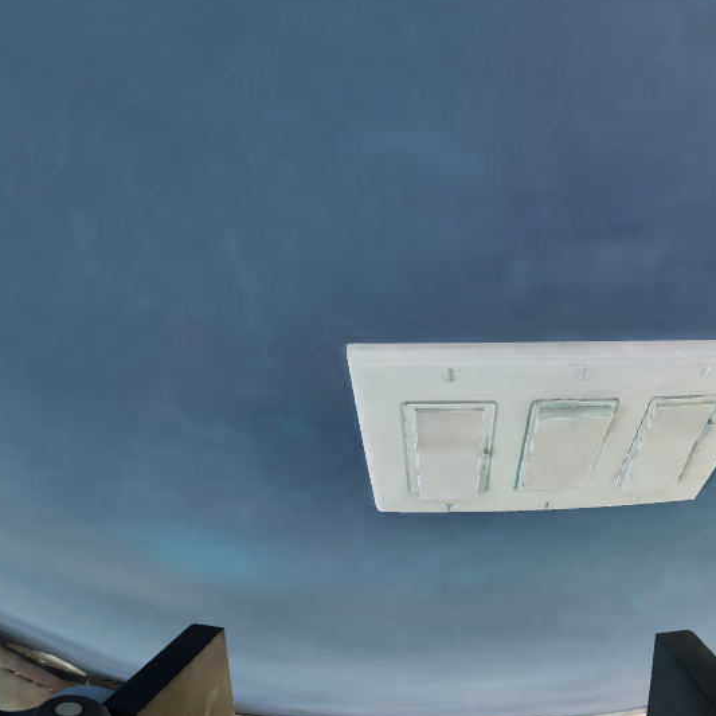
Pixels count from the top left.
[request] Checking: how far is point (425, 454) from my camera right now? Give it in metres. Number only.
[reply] 0.231
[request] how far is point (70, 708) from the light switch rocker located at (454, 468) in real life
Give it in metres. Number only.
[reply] 0.186
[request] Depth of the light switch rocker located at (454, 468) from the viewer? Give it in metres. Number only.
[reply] 0.236
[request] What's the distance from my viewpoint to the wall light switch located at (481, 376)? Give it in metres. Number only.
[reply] 0.196
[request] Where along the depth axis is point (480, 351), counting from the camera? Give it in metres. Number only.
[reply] 0.191
